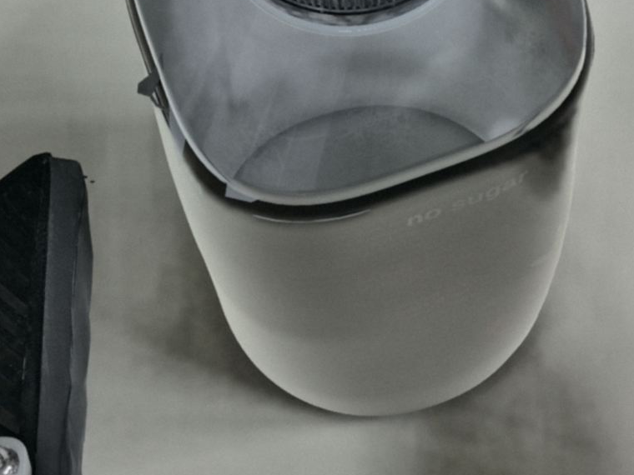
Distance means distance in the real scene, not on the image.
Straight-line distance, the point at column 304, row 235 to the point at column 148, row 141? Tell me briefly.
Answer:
Somewhere around 12.9 centimeters.
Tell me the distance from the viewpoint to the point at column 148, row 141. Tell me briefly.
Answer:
Roughly 59.8 centimeters from the viewpoint.
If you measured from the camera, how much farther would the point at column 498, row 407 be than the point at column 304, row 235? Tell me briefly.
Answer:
Roughly 10.1 centimeters.
